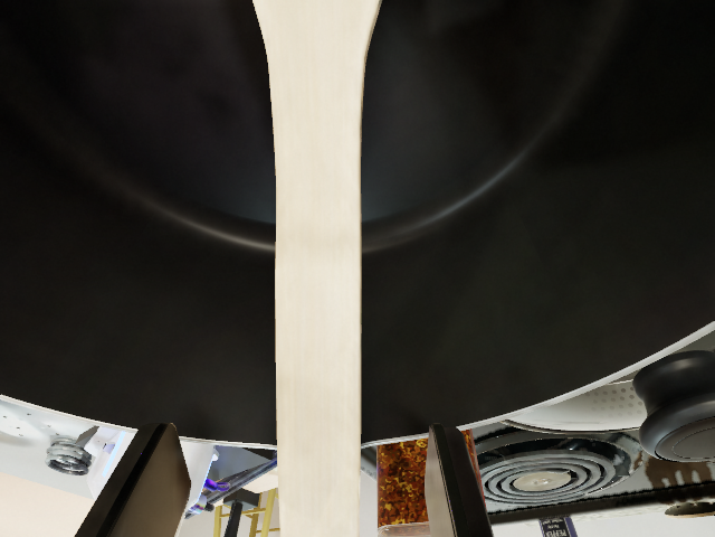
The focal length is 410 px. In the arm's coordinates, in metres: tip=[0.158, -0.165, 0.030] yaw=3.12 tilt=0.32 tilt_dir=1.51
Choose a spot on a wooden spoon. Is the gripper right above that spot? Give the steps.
Wooden spoon: at (315, 102)
Spot straight below the gripper: (315, 372)
Offset right in the image ≈ 0.002 m
Offset up in the image ≈ 0.058 m
Image right, in the arm's axes = (cos(yaw), sin(yaw)) = (cos(3.12), sin(3.12)) = (-1.000, 0.022)
Image up, in the arm's axes = (-sin(yaw), cos(yaw)) = (-0.022, -1.000)
Move = offset right · image right + offset up · image up = 0.002 · (-1.000, 0.022) + 0.058 · (-0.022, -1.000) = (-0.003, -0.058) m
Goal = tip + move = (0.158, -0.165) + (-0.003, -0.058) = (0.155, -0.223) m
Length of the move = √((-0.003)² + (-0.058)²) = 0.058 m
Lined up (within 0.02 m)? 0.058 ≥ 0.02, so no
